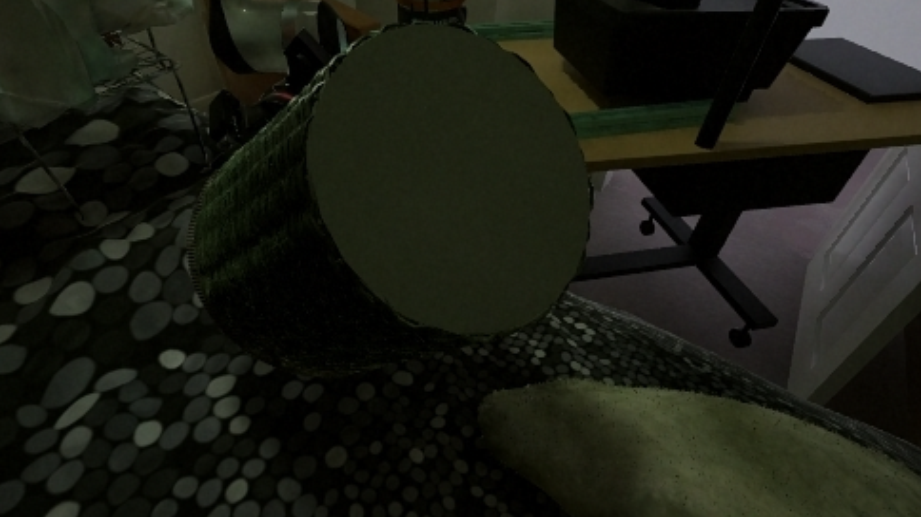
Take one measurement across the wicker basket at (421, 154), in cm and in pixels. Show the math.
Actual size ≈ 18.0 cm
Edges: (287, 104), (509, 336)
Apparent size = √((509 − 287)² + (336 − 104)²) = 321 px
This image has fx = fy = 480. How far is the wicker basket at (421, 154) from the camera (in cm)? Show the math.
Depth = focal length × actual size ÷ apparent size = 480 × 18.0 ÷ 321 = 26.9 cm
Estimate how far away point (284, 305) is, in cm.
32.1
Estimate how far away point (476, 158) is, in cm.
28.7
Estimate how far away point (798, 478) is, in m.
0.38
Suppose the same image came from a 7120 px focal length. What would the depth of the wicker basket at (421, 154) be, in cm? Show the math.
Depth = focal length × actual size ÷ apparent size = 7120 × 18.0 ÷ 321 = 399.3 cm
